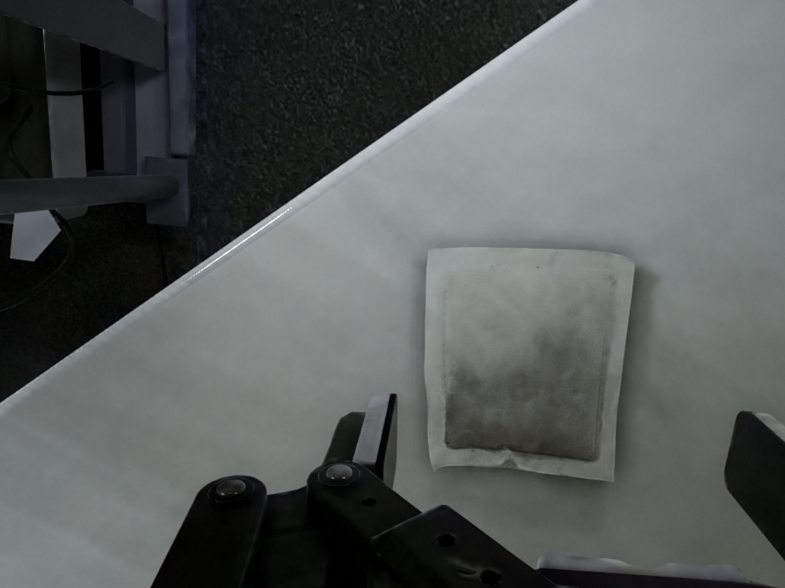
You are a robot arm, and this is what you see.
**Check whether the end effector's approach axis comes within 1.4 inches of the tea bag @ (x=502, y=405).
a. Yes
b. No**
a.

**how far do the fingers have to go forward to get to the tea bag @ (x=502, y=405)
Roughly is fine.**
1 inch.

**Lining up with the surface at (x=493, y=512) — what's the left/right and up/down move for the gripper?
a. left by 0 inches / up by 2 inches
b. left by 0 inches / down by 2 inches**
b.

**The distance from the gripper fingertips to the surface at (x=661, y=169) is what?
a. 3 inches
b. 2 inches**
a.

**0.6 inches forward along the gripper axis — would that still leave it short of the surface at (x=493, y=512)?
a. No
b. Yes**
b.

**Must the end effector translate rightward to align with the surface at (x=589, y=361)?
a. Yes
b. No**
a.

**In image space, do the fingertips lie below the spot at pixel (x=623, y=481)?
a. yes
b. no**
b.

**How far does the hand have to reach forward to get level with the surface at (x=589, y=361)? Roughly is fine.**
1 inch.

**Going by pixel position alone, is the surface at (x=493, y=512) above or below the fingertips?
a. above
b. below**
b.

